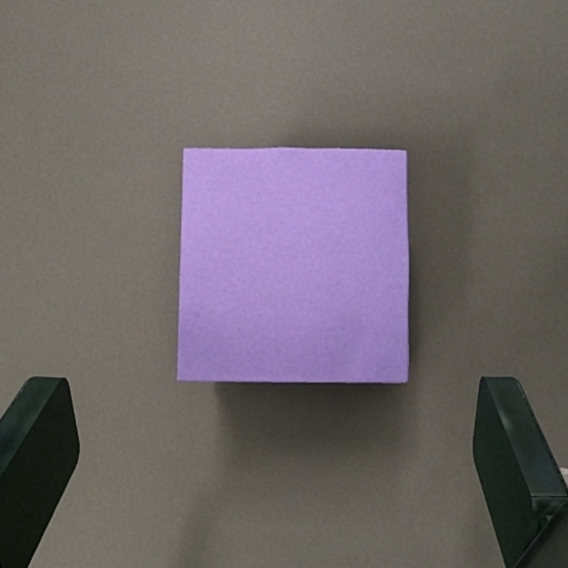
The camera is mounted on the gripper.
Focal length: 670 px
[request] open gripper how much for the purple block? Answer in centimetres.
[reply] 6.0
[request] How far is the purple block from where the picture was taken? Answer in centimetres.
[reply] 17.8
